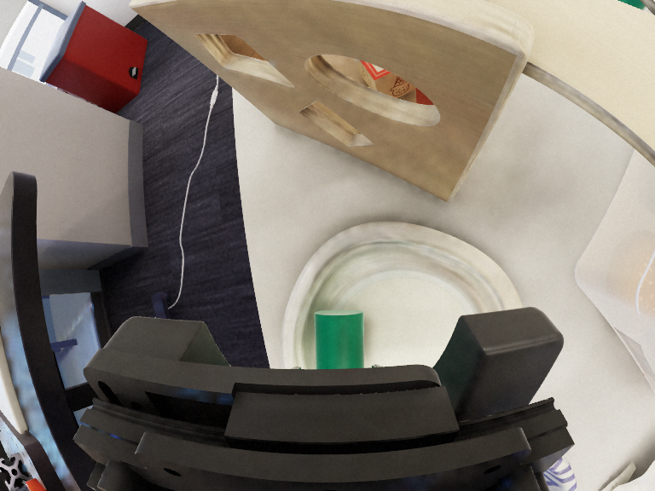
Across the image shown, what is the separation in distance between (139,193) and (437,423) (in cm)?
156.9

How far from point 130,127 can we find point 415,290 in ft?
5.442

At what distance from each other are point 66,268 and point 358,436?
1.808 m

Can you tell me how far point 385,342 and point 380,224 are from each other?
73 mm

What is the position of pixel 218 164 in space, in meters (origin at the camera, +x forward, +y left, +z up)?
(1.127, 0.452, 0.339)

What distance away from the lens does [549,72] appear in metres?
0.038

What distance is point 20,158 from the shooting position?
2.041ft

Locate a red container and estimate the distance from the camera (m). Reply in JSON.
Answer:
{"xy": [107, 60], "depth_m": 1.115}

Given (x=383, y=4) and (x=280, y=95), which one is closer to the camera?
(x=383, y=4)

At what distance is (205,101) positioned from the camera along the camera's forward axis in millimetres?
1178

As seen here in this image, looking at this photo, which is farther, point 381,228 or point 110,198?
point 110,198

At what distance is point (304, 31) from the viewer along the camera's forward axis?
61 mm

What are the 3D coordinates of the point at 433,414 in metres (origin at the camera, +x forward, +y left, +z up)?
(0.031, -0.013, -0.021)

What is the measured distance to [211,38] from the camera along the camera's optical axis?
96 millimetres

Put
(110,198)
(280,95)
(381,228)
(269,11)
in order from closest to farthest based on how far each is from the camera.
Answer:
(269,11), (280,95), (381,228), (110,198)

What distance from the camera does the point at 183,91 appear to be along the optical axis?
1.234 meters

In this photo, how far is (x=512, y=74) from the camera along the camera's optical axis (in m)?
0.039

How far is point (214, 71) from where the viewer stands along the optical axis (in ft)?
0.419
